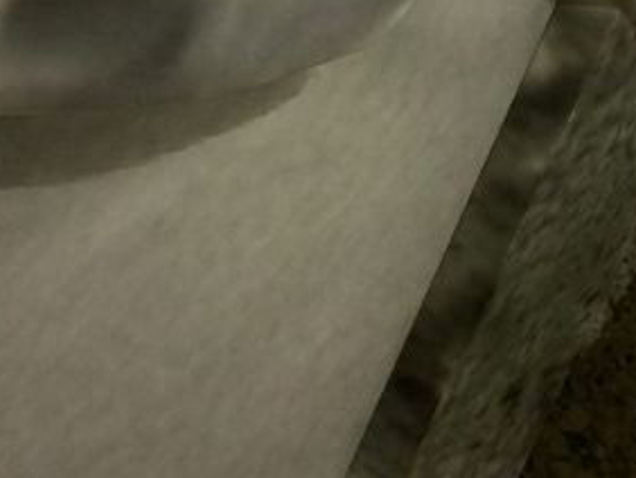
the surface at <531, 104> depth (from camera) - 80.3 centimeters
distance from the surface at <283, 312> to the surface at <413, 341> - 9.6 centimeters
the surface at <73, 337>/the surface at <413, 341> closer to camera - the surface at <73, 337>
